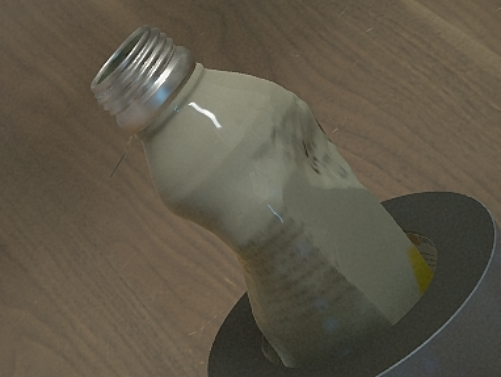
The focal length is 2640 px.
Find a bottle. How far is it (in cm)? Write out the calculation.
Pixel: (298, 235)
Edge pixels: (200, 226), (325, 132)
Apparent span = sqrt((325 - 200)^2 + (226 - 132)^2) = 156 px
True span: about 6.2 cm
Distance from the camera = focal length * true span / apparent span = 2640 * 6.2 / 156 = 104.9 cm
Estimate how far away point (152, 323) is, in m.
1.209
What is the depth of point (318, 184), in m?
0.980
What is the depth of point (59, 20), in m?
1.618
